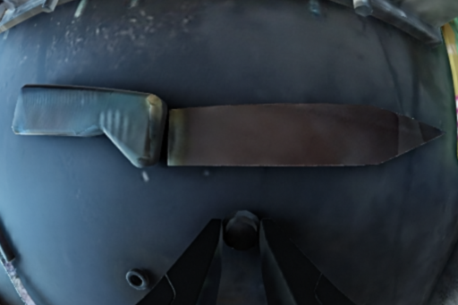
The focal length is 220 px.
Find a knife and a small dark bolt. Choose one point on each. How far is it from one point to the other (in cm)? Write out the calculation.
Knife: at (293, 136), depth ≈ 8.1 cm
Small dark bolt: at (244, 230), depth ≈ 7.6 cm
Gap in the image plane ≈ 4.0 cm
Depth gap = 8.1 - 7.6 = 0.5 cm
Distance = √(gap in the image plane² + depth gap²) = √(4.0² + 0.5²) = 4.0 cm
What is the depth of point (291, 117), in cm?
8.0
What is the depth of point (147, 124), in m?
0.069
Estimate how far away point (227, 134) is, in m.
0.081
